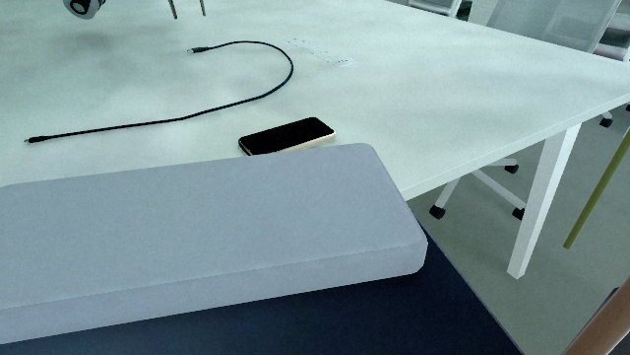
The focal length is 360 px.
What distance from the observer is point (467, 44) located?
1027 millimetres

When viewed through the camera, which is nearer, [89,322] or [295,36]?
[89,322]

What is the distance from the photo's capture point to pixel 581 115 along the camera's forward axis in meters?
0.69

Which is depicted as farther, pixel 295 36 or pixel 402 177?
pixel 295 36

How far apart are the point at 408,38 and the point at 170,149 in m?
0.79

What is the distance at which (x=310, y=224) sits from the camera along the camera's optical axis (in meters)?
0.23

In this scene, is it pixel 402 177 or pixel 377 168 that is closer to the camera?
pixel 377 168

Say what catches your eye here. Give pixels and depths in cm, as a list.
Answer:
- white power strip (335, 57): 93.4 cm
- light grey slab (98, 274): 20.4 cm

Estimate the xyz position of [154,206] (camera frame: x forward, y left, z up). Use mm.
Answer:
(251, 111, -20)

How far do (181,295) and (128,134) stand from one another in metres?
0.51

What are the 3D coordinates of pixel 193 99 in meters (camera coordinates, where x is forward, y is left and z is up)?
(0.741, 0.248, 0.160)

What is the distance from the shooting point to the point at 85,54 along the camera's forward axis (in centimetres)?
96.5

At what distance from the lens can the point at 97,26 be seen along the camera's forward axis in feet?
3.92

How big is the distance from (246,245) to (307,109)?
51.2 centimetres

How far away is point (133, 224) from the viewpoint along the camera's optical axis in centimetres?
23.7

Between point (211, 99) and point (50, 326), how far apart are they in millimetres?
599

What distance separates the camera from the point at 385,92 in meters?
0.77

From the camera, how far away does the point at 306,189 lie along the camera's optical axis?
0.856ft
